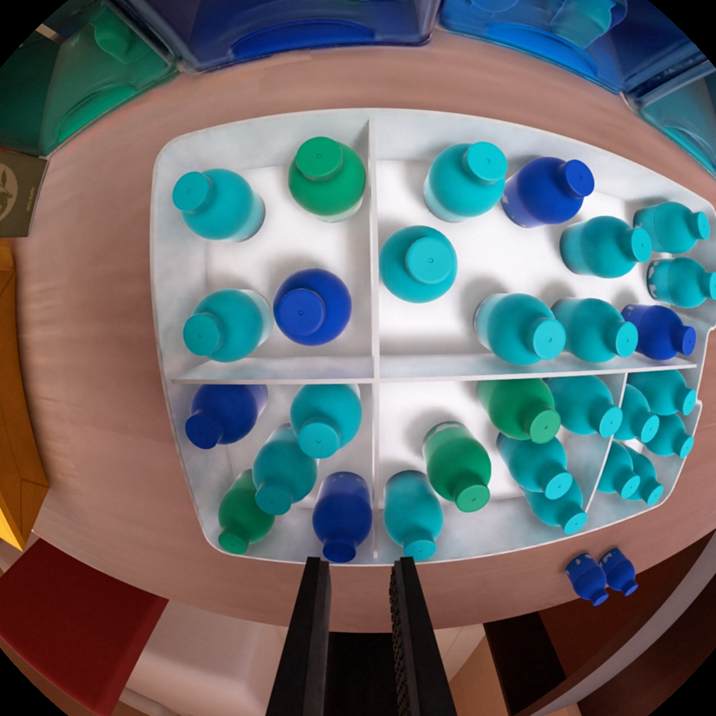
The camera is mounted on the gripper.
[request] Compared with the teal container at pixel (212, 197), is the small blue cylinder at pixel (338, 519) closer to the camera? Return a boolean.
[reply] false
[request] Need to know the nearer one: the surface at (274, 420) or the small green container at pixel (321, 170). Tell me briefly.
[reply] It's the small green container at pixel (321, 170).
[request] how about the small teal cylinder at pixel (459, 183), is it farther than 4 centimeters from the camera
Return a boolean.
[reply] true
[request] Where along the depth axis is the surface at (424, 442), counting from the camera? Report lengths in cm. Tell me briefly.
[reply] Depth: 13.1 centimeters.
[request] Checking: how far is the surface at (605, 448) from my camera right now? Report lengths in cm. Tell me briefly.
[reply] Somewhere near 10.5 centimeters.
